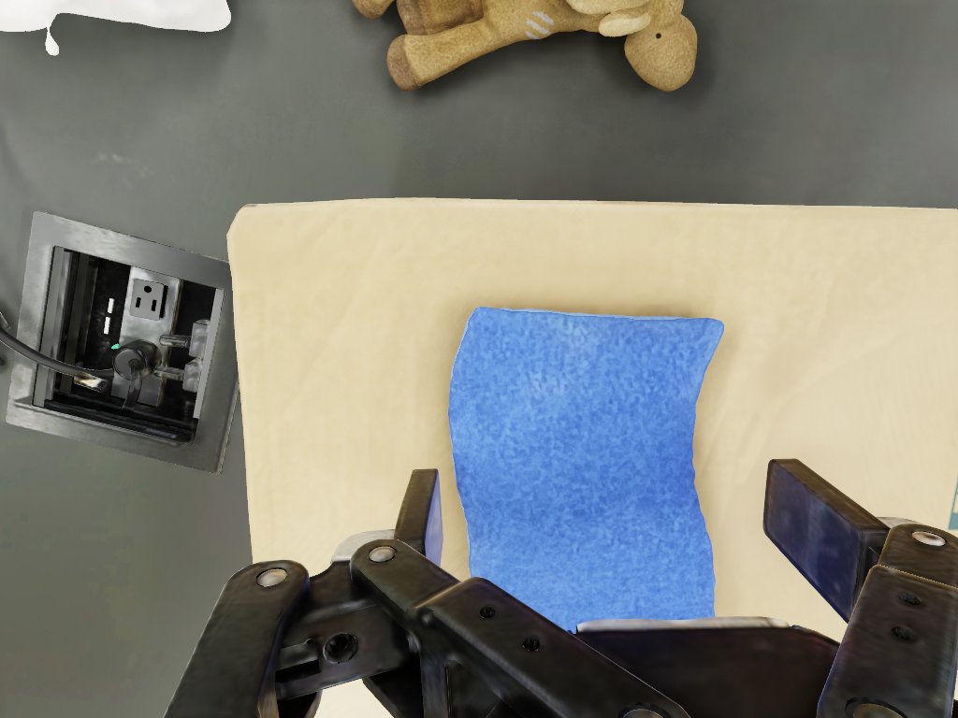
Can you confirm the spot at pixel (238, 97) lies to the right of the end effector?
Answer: nope
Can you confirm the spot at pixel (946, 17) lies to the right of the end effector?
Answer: yep
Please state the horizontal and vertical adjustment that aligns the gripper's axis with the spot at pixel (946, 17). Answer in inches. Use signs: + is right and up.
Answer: [10.9, 7.7]
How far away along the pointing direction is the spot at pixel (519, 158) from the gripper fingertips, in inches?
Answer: 10.9
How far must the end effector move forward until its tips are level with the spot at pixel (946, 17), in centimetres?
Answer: 28.3
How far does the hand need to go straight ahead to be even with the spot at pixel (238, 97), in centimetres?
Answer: 27.6
